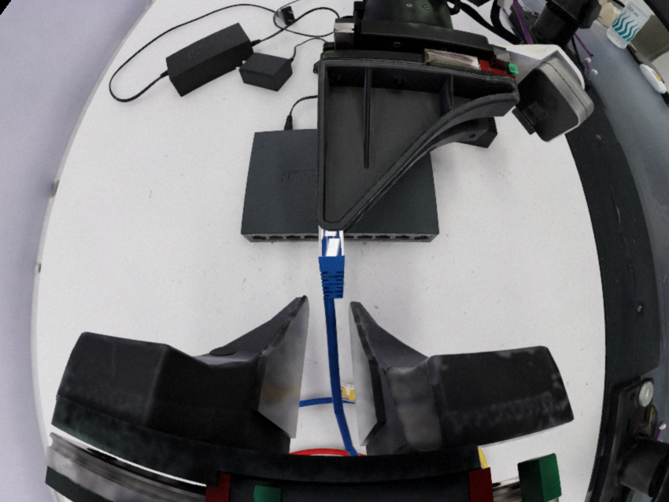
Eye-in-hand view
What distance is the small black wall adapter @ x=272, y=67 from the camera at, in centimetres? Approximately 27.2 cm.
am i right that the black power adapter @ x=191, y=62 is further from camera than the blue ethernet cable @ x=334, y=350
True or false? true
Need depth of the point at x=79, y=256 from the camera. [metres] 0.259 m, roughly.
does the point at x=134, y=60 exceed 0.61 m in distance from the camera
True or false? false
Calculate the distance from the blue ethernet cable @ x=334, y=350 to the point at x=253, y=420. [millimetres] Estimated: 81 mm.
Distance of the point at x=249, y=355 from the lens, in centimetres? 7.4 cm from the camera.
